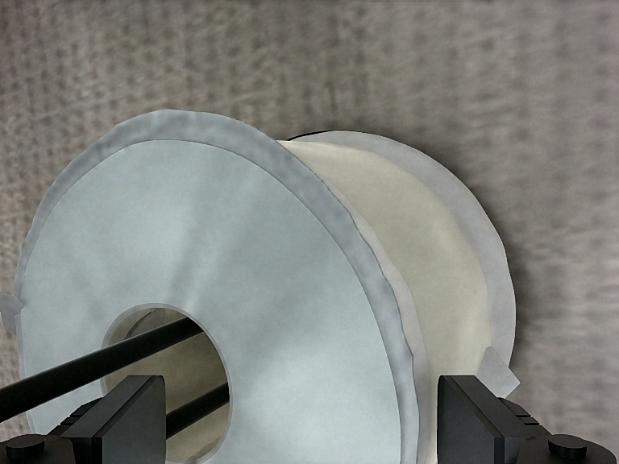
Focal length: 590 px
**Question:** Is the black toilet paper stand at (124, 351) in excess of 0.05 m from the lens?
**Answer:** Yes

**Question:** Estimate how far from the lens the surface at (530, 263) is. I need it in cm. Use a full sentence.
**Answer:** In camera coordinates, the surface at (530, 263) has a depth of 19.9 cm.

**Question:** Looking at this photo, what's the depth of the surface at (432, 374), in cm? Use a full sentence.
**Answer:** From where the picture was taken, the surface at (432, 374) is about 13.4 cm away.

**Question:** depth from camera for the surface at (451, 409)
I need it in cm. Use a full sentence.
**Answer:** Seen from the camera, the surface at (451, 409) lies at a depth of 11.4 cm.

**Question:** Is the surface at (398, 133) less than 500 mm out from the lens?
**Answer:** Yes

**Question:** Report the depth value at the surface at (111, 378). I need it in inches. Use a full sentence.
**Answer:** The camera sees the surface at (111, 378) at a depth of 6.2 in.

